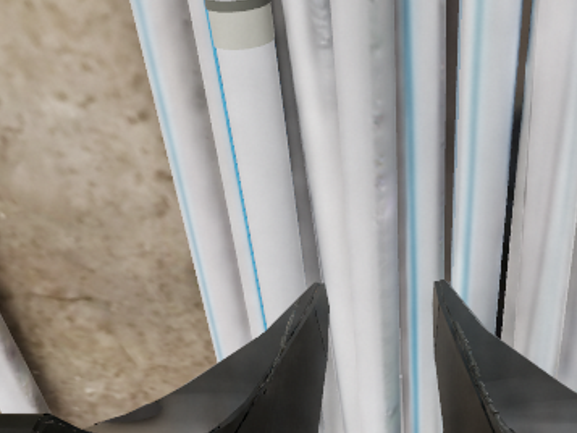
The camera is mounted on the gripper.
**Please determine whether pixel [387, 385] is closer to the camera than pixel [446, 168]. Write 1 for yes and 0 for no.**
0

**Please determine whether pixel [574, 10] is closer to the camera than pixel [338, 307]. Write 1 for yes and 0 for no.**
1

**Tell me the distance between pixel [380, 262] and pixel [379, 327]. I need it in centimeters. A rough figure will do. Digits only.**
3

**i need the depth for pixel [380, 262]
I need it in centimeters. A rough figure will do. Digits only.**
19

